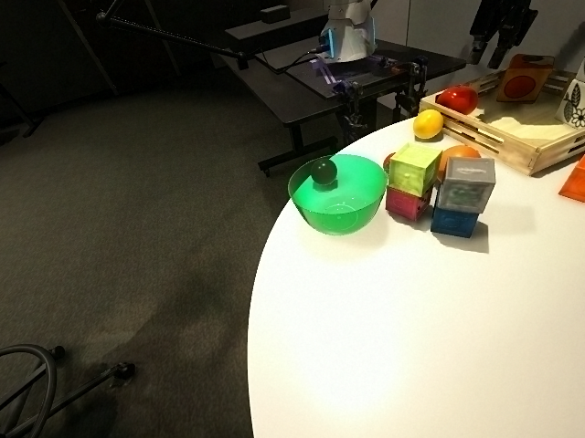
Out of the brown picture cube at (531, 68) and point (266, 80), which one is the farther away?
point (266, 80)
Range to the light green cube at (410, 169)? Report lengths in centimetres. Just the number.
39.4
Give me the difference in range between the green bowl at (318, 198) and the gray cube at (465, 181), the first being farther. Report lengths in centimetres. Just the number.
16.2
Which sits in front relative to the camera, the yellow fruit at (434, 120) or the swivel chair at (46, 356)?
yellow fruit
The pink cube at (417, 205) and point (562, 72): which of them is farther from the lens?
point (562, 72)
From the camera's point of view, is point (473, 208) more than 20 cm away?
Yes.
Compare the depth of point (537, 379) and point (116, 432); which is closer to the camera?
point (537, 379)
